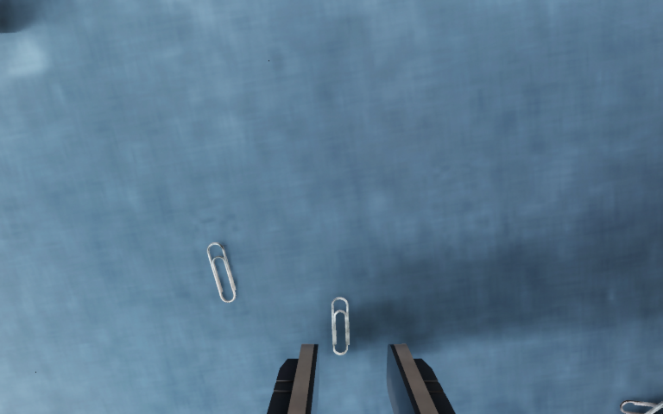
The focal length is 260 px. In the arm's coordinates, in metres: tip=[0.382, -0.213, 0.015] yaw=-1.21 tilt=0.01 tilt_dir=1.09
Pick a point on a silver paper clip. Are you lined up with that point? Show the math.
Silver paper clip: pixel (340, 354)
Spot straight below the gripper: (351, 342)
Offset right in the picture ≈ -0.005 m
Offset up in the picture ≈ -0.005 m
Picture right, in the arm's axes = (cos(yaw), sin(yaw)) = (cos(-1.21), sin(-1.21)) = (0.353, -0.936)
Picture up, in the arm's axes = (-sin(yaw), cos(yaw)) = (0.936, 0.353)
Move = offset right × picture right + offset up × picture up = -0.005 × (0.353, -0.936) + (-0.005) × (0.936, 0.353) = (-0.006, 0.003) m
Goal = tip + move = (0.382, -0.213) + (-0.006, 0.003) = (0.376, -0.210) m
Distance to move = √((-0.006)² + 0.003²) = 0.007 m
Lined up (within 0.02 m)? 0.007 < 0.02, so yes
